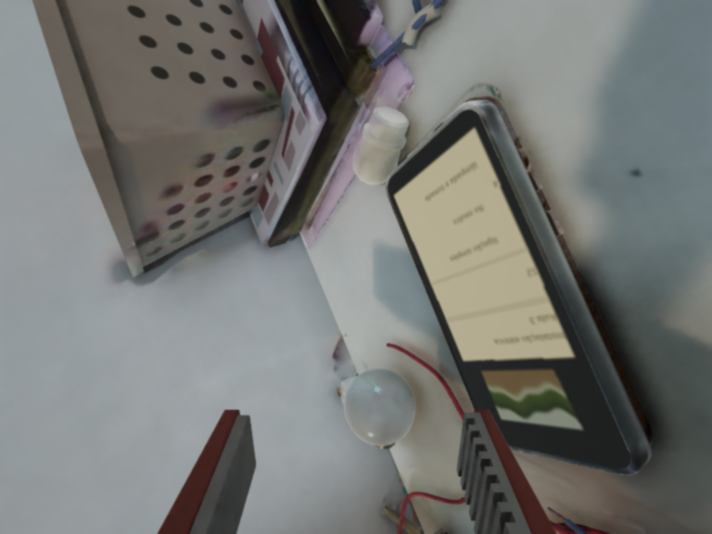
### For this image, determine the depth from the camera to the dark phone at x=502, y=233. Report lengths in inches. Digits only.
6.4

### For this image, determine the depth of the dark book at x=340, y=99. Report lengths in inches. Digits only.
8.5

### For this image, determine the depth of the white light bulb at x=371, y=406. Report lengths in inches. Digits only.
10.5

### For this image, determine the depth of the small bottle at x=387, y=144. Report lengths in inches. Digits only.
8.4

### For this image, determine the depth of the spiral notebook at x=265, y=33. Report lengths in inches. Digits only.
9.6

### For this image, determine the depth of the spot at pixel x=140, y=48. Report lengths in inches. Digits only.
8.1

